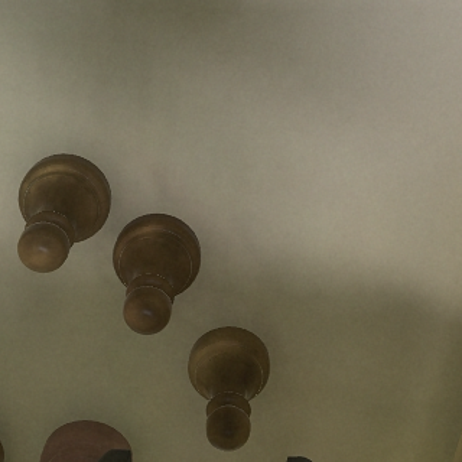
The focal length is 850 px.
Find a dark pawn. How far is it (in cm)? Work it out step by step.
Pixel: (234, 373)
Edges: (195, 389), (264, 389)
Size in the image = 264 - 195 = 69 px
Real size ≈ 1.1 cm
Distance = focal length × real size / size in the image = 850 × 1.1 / 69 = 13.6 cm
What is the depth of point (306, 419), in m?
0.144
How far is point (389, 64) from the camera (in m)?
0.118
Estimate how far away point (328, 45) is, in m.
0.117
